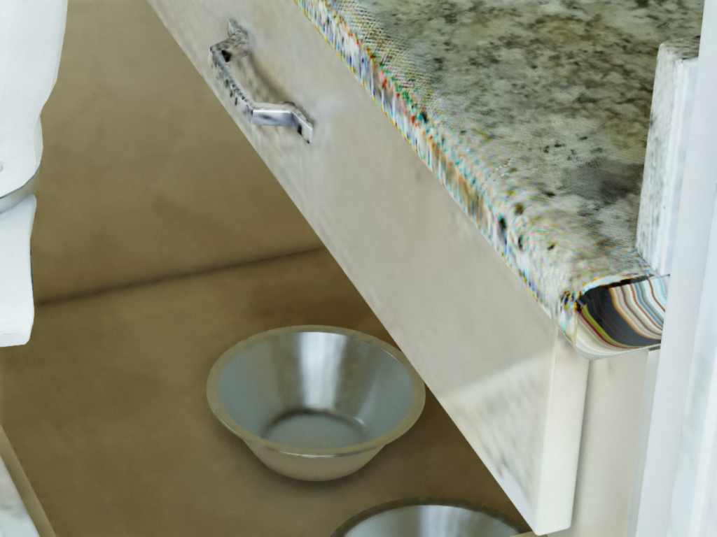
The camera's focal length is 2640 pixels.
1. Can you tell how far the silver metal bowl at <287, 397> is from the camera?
Approximately 1.75 m.
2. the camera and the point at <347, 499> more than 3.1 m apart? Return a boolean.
False
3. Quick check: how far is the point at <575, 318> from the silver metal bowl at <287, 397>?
The distance is about 0.66 m.
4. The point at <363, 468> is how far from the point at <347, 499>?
Around 0.03 m.
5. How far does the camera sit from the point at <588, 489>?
About 1.21 m from the camera.
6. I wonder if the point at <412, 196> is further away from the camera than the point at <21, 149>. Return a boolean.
True
